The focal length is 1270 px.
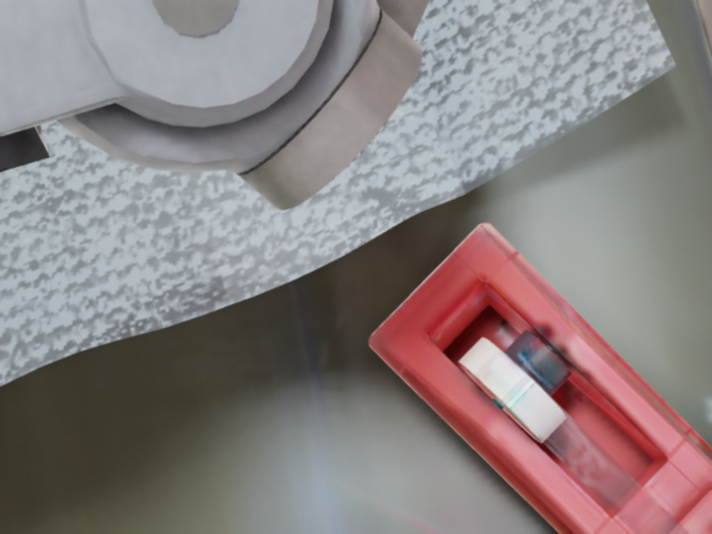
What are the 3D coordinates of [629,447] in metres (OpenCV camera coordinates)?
(0.104, 0.068, 0.483)

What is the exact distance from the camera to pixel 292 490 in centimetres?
51.2

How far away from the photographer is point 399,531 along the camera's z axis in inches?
19.82

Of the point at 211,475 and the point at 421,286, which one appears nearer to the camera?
the point at 421,286

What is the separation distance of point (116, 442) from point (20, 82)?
27.3 cm

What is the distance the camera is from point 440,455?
1.663 ft

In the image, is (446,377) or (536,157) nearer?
(446,377)

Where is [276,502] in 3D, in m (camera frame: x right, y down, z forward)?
(-0.032, 0.094, 0.512)

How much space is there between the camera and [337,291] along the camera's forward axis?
524 millimetres

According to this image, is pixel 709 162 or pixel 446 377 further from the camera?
pixel 709 162

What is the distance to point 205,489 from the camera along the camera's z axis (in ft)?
1.69

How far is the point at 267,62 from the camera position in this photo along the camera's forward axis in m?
0.28

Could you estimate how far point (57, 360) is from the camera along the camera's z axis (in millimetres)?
533

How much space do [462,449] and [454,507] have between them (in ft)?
0.08

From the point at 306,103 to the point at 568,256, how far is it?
9.17 inches

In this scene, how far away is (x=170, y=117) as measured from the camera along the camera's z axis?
0.947ft

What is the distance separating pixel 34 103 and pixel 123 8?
0.094ft
